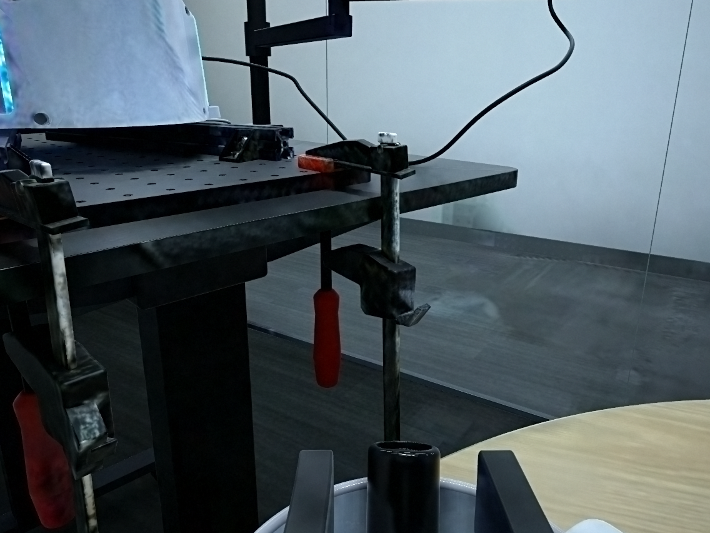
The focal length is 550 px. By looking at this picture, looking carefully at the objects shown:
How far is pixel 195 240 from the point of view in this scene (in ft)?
0.93

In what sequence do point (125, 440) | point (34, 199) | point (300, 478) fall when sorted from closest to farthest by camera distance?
1. point (300, 478)
2. point (34, 199)
3. point (125, 440)

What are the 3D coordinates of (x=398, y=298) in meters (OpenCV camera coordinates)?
(0.029, 0.022, 0.370)

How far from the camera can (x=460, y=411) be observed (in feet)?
5.58

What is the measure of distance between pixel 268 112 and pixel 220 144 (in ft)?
1.11

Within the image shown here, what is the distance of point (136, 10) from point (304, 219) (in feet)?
0.62

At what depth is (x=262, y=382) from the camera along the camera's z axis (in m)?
1.86

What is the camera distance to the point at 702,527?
301mm

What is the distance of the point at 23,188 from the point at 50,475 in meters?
0.18

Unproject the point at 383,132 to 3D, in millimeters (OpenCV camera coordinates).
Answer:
(18, -86, 352)

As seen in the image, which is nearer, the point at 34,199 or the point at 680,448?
the point at 34,199

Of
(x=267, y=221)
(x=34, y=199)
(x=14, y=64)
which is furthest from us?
(x=14, y=64)

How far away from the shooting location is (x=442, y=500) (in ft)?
0.50

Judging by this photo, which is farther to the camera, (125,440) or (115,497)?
(125,440)

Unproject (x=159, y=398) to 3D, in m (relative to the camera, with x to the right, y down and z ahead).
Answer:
(-0.141, 0.095, 0.398)

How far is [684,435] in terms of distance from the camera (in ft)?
1.25

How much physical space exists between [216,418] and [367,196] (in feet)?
0.67

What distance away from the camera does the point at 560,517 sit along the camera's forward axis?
30.8 centimetres

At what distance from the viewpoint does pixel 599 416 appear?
401 mm

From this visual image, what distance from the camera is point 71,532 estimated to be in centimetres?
124.0

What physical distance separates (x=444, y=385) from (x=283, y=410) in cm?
52.5

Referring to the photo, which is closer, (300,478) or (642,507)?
(300,478)

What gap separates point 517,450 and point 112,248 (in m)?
0.28
